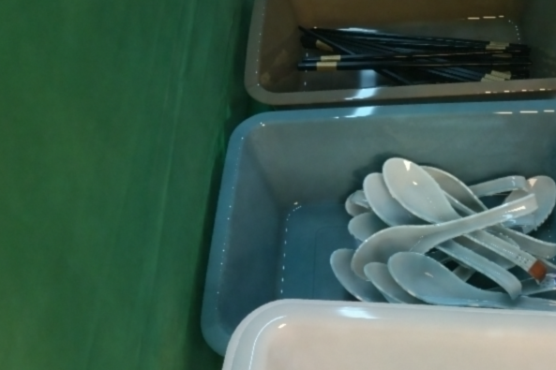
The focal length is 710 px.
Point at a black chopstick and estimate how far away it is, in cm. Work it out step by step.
Location: (335, 66)
Endpoints: (297, 66), (532, 62)
Size in pixels = √((532 - 297)² + (66 - 62)²) = 235 px
True size ≈ 23.9 cm
Distance = focal length × true size / size in pixels = 710 × 23.9 / 235 = 72.2 cm
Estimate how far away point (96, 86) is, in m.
0.369
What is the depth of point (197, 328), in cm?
52.6
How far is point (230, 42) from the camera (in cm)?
66.0
